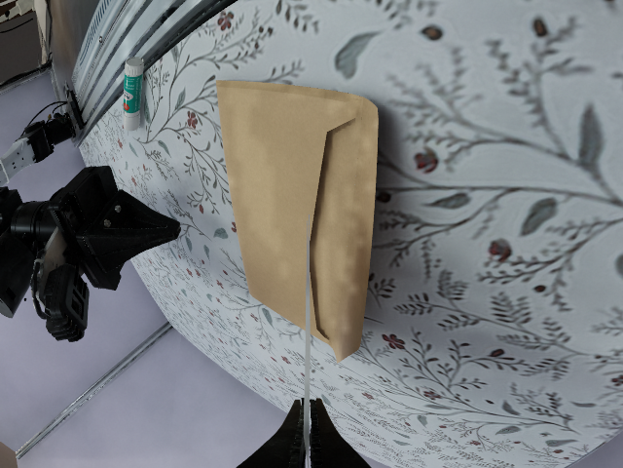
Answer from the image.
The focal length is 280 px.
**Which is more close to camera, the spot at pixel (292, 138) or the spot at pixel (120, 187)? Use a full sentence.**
Of the spot at pixel (292, 138) and the spot at pixel (120, 187), nearest the camera position is the spot at pixel (292, 138).

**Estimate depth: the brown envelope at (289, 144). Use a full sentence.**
The camera is separated from the brown envelope at (289, 144) by 15.5 cm.

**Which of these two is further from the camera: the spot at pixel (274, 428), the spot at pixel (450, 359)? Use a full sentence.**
In this photo, of the spot at pixel (274, 428) and the spot at pixel (450, 359), the more distant one is the spot at pixel (274, 428).

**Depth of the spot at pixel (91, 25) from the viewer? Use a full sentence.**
The camera is separated from the spot at pixel (91, 25) by 23.4 cm.

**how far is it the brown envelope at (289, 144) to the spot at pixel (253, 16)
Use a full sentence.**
As the crow flies, the brown envelope at (289, 144) to the spot at pixel (253, 16) is 8.1 cm.

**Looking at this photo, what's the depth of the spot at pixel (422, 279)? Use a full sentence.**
Looking through the camera, the spot at pixel (422, 279) is about 15.5 cm away.

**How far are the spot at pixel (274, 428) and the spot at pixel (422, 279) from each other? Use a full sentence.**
A straight line from the spot at pixel (274, 428) to the spot at pixel (422, 279) would be 63.9 cm long.

